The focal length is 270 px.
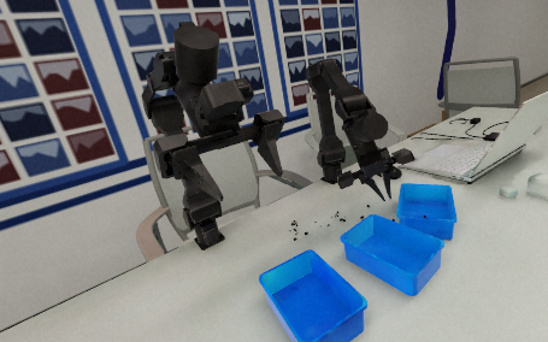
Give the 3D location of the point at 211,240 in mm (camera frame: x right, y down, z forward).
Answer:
(-153, 171, 728)

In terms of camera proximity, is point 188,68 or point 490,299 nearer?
point 188,68

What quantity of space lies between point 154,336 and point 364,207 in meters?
0.56

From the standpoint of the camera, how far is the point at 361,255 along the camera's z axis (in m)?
0.54

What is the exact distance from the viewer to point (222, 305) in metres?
0.56

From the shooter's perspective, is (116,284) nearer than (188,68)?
No

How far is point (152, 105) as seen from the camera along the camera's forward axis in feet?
2.15

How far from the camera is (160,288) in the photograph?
0.64 metres

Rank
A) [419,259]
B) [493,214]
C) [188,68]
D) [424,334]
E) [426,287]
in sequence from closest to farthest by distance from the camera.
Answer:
1. [188,68]
2. [424,334]
3. [426,287]
4. [419,259]
5. [493,214]

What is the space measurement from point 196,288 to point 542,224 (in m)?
0.77

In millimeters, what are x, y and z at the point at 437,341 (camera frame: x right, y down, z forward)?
(247, 251, 404)

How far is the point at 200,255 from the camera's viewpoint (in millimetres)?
716

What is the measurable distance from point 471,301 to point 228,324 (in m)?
0.42

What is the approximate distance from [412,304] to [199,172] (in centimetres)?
41.8

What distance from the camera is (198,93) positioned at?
0.41 metres

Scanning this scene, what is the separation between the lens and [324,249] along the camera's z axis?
2.101 feet

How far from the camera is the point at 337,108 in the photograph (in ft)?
2.13
